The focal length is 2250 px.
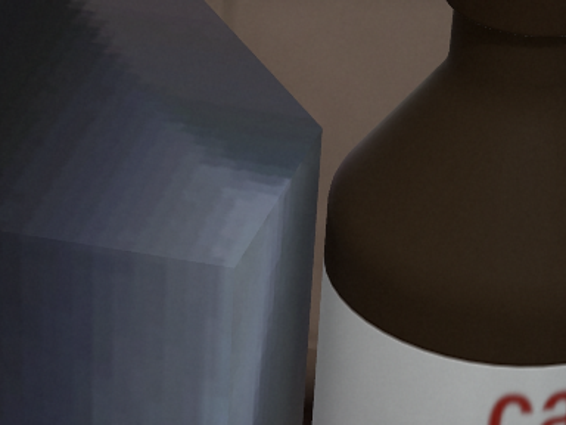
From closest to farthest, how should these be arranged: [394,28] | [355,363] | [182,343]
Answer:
[182,343], [355,363], [394,28]

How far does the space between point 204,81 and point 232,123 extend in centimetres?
1.5

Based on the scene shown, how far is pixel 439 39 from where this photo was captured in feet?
1.770

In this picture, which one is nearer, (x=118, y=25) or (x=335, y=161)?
(x=118, y=25)

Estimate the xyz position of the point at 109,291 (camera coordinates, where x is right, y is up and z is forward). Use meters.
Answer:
(-0.028, -0.013, 0.358)

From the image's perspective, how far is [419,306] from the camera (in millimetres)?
376

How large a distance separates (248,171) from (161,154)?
0.015 m

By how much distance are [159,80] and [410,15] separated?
148 mm

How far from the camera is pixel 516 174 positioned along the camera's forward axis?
372 millimetres

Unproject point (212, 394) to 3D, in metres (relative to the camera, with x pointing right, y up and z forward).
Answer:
(-0.011, -0.029, 0.365)

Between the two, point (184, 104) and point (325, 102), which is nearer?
point (184, 104)

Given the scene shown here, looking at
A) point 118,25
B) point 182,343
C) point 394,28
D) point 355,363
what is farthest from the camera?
point 394,28

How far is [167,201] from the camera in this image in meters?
0.367

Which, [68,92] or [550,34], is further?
[68,92]

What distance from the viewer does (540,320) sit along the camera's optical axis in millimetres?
372

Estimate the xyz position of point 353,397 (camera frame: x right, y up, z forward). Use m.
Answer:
(0.012, -0.033, 0.397)

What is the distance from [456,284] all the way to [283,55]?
0.620 feet

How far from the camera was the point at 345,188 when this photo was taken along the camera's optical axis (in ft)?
1.285

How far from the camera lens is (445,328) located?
1.233ft

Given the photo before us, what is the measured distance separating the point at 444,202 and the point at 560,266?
2.2 cm

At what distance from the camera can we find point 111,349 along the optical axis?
36.4 cm

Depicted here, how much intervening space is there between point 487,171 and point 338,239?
31 mm

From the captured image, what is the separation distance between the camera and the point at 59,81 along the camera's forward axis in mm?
399
